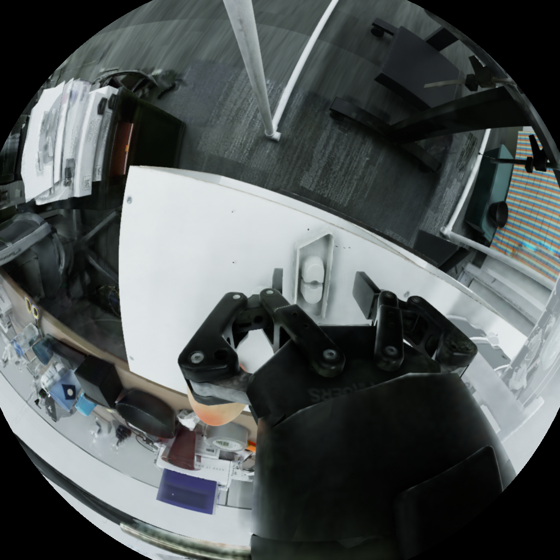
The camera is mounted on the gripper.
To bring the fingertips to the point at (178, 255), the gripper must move 0.127 m to the left, 0.014 m up and 0.019 m forward.
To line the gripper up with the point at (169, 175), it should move 0.127 m to the left and 0.088 m up.
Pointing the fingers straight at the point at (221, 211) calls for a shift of 0.081 m to the left and 0.051 m up.
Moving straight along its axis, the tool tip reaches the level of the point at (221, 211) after 0.020 m.
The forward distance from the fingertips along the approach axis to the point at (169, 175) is 0.020 m.
